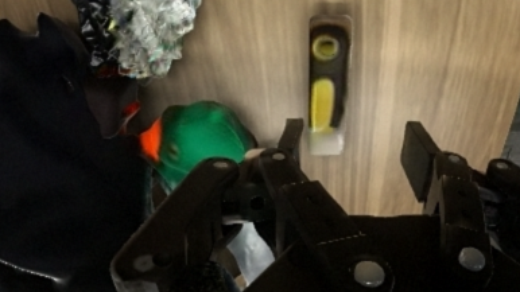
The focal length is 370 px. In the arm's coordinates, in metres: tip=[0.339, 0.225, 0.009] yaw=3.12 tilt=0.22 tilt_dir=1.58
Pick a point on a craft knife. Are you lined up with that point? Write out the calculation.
Craft knife: pixel (338, 37)
Going straight down, the gripper lands at: (334, 64)
Offset right in the picture ≈ 0.002 m
Offset up in the picture ≈ 0.019 m
Picture right, in the arm's axes = (cos(yaw), sin(yaw)) = (cos(3.12), sin(3.12)) = (-1.000, 0.022)
Picture up, in the arm's axes = (-sin(yaw), cos(yaw)) = (-0.022, -1.000)
Move = offset right · picture right + offset up · picture up = 0.002 · (-1.000, 0.022) + 0.019 · (-0.022, -1.000) = (-0.002, -0.019) m
Goal = tip + move = (0.339, 0.225) + (-0.002, -0.019) = (0.337, 0.206) m
Distance to move = √((-0.002)² + (-0.019)²) = 0.019 m
Lined up (within 0.02 m)? 0.019 < 0.02, so yes
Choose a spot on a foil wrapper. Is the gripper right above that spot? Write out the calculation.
Foil wrapper: pixel (116, 2)
Going straight down, the gripper lands at: (334, 64)
Offset right in the picture ≈ -0.125 m
Offset up in the picture ≈ 0.051 m
Picture right, in the arm's axes = (cos(yaw), sin(yaw)) = (cos(3.12), sin(3.12)) = (-1.000, 0.022)
Picture up, in the arm's axes = (-sin(yaw), cos(yaw)) = (-0.022, -1.000)
Move = offset right · picture right + offset up · picture up = -0.125 · (-1.000, 0.022) + 0.051 · (-0.022, -1.000) = (0.124, -0.054) m
Goal = tip + move = (0.339, 0.225) + (0.124, -0.054) = (0.463, 0.171) m
Distance to move = √(0.124² + (-0.054)²) = 0.135 m
Lined up (within 0.02 m)? 0.135 ≥ 0.02, so no
